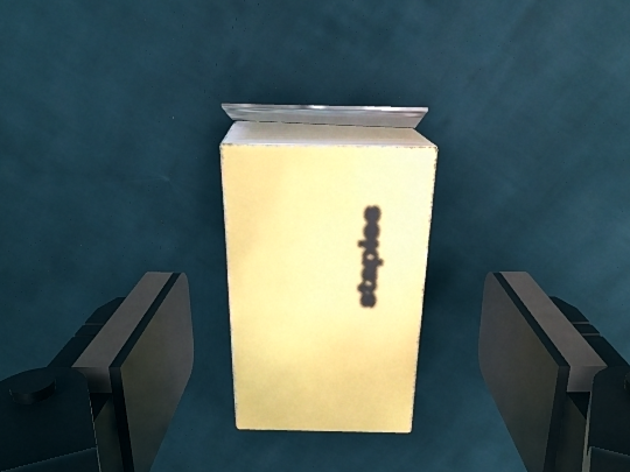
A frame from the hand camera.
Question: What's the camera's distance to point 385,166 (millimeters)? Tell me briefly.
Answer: From the viewpoint of this photo, point 385,166 is 100 mm away.

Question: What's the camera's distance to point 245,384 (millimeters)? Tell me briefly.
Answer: From the viewpoint of this photo, point 245,384 is 115 mm away.

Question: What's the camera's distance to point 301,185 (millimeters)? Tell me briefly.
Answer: From the viewpoint of this photo, point 301,185 is 102 mm away.

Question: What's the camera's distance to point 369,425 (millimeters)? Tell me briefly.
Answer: From the viewpoint of this photo, point 369,425 is 117 mm away.

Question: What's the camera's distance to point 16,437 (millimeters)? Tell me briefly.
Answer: From the viewpoint of this photo, point 16,437 is 65 mm away.

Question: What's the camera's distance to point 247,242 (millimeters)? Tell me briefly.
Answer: From the viewpoint of this photo, point 247,242 is 106 mm away.

